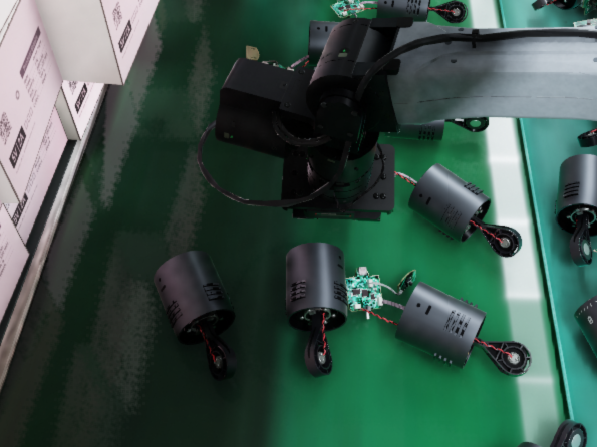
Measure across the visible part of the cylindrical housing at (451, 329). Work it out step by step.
Physical span ≈ 11.9 cm
Edges: (405, 307), (528, 368)
Span in the image = sqrt((528 - 405)^2 + (368 - 307)^2) = 137 px
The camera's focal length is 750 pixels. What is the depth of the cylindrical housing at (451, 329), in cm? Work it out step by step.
Distance = focal length * physical span / span in the image = 750 * 11.9 / 137 = 65.1 cm
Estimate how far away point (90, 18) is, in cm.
67.4
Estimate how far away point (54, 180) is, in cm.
80.2
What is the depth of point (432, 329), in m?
0.651
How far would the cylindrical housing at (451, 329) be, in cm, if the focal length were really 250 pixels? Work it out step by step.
Distance = focal length * physical span / span in the image = 250 * 11.9 / 137 = 21.7 cm
